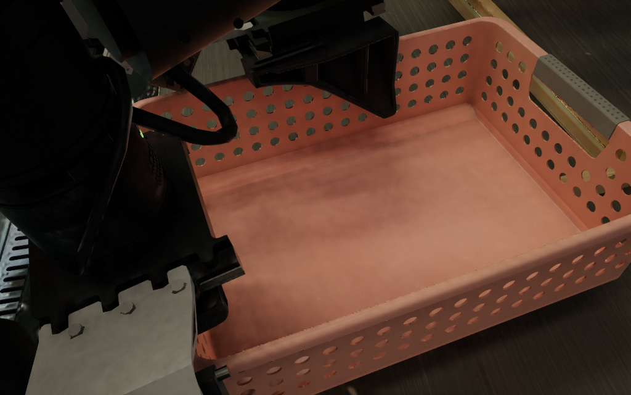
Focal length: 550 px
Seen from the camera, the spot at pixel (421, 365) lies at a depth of 395 millimeters.
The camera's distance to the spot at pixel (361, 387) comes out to 386 millimeters.
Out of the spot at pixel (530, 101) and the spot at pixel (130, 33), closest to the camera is the spot at pixel (130, 33).
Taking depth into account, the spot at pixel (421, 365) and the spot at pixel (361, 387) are 46 millimeters apart.
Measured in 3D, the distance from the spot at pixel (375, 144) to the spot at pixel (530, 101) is 123 millimeters.
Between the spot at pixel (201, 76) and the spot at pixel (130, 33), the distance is 488 millimeters.
